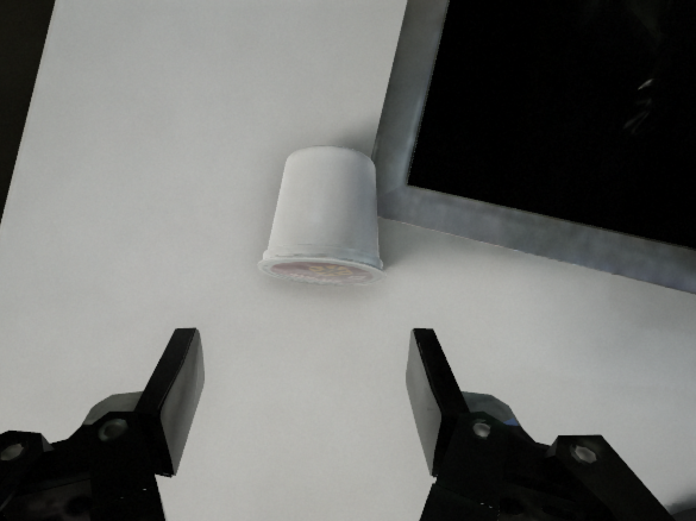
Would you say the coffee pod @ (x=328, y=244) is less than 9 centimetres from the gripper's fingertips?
Yes.
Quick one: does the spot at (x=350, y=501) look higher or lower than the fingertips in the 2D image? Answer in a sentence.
In the 2D image, the spot at (x=350, y=501) appears lower than the fingertips.
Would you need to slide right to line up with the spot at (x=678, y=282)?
Yes.
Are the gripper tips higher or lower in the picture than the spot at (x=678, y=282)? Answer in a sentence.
The gripper tips are lower in the picture.
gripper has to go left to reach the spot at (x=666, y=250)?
No.
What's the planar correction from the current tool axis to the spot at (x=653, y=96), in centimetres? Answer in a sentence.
Aligning the claw with the spot at (x=653, y=96) in gripper coordinates takes 24.4 centimetres to the right and 5.5 centimetres up.
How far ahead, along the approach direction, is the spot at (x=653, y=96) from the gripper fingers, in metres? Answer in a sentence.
The forward distance from the fingertips along the approach axis to the spot at (x=653, y=96) is 0.224 metres.
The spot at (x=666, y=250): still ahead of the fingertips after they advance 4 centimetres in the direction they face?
Yes.
